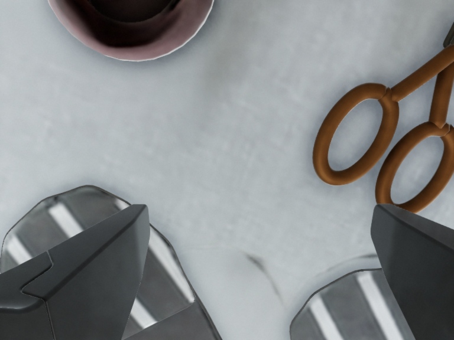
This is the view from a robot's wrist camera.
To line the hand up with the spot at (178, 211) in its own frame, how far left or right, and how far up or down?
Left 29 mm and down 16 mm.

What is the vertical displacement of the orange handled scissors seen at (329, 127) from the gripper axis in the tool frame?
Up 18 mm.

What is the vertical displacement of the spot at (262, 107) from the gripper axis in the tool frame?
Up 24 mm.

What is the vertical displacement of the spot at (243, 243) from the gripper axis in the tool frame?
Down 30 mm.

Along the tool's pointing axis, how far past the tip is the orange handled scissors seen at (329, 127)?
~37 mm.

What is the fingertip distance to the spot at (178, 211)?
~48 mm.

